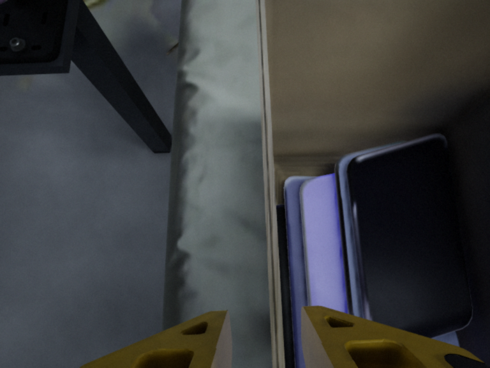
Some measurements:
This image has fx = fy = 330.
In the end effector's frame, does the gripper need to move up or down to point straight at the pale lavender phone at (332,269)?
In gripper coordinates, pointing straight at the pale lavender phone at (332,269) requires the gripper to move down.
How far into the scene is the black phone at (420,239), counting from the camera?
9.2 in from the camera.
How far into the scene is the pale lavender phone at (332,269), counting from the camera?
9.8 in from the camera.
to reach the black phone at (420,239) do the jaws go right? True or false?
true
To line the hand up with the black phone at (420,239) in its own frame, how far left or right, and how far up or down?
It's 4.6 in to the right and 2.2 in down.
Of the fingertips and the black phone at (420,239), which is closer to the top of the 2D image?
The black phone at (420,239) is nearer the top of the 2D image than the fingertips.
